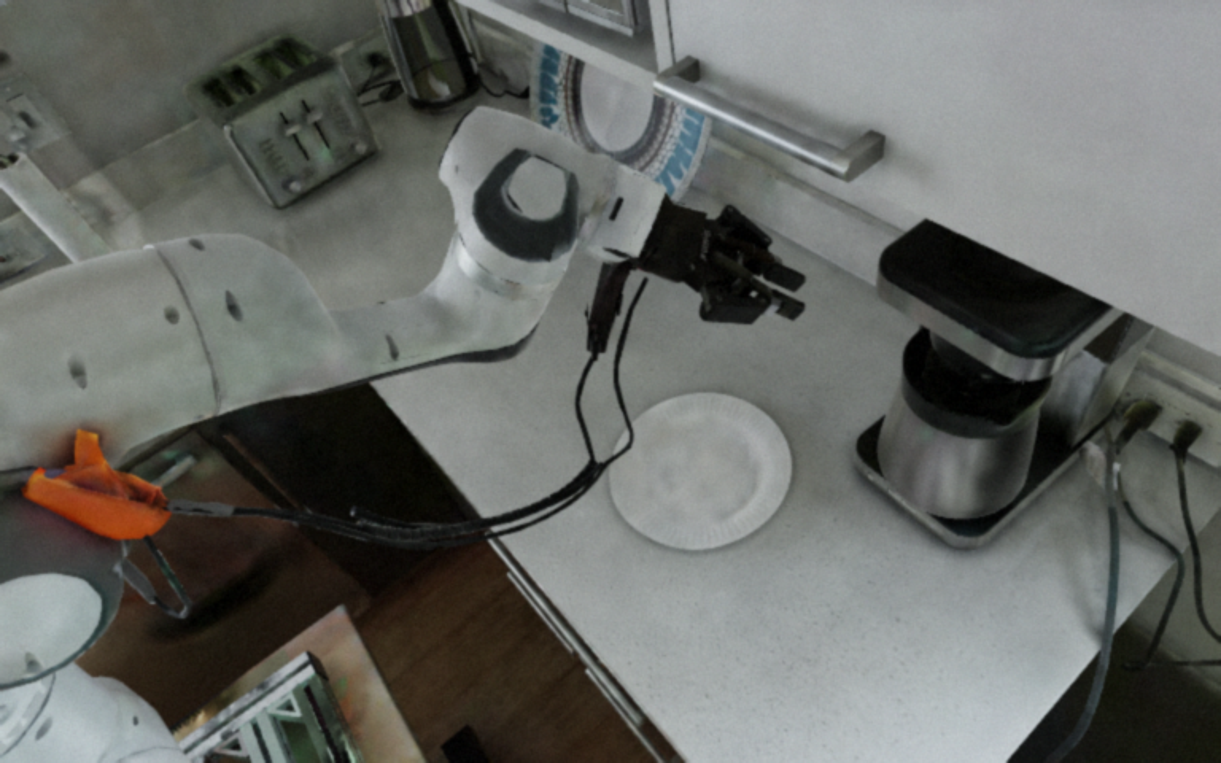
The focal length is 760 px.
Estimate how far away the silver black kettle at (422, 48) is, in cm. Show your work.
Physical size ~ 18.9 cm
Edges: (392, 59), (476, 31)
Size in the image = sqrt((476 - 392)**2 + (59 - 31)**2) = 89 px
Depth = focal length * physical size / size in the image = 760 * 18.9 / 89 = 161.4 cm
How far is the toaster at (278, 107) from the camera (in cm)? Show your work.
Physical size ~ 31.0 cm
Edges: (245, 52), (325, 185)
Size in the image = sqrt((325 - 245)**2 + (185 - 52)**2) = 155 px
Depth = focal length * physical size / size in the image = 760 * 31.0 / 155 = 152.0 cm
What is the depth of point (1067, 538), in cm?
82.5
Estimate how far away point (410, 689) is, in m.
1.797
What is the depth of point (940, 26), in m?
0.380
